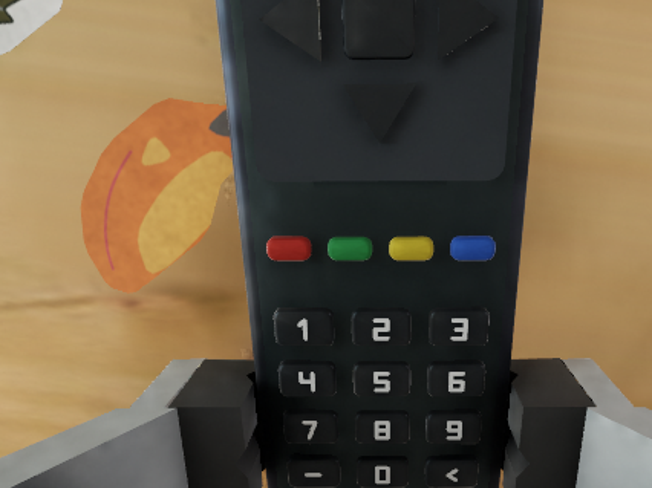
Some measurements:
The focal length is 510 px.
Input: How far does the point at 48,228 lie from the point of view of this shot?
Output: Its depth is about 14.0 cm.
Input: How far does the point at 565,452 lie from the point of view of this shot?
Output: Somewhere near 6.2 cm.
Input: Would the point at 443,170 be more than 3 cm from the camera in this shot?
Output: yes
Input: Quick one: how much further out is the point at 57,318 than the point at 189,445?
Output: By about 7.8 cm.
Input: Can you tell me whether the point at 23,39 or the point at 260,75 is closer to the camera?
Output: It looks like the point at 260,75 is nearer.
